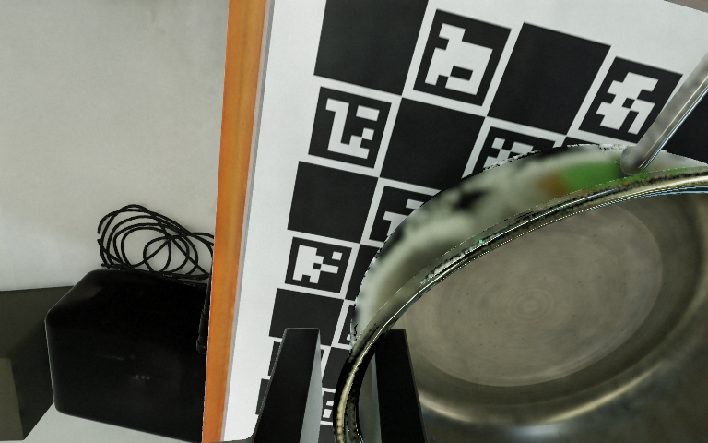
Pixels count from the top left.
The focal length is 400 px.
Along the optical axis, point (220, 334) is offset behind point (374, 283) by five inches.
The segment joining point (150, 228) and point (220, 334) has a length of twenty-nine inches.
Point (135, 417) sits thirty-five inches from the camera.
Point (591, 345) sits four inches from the camera.
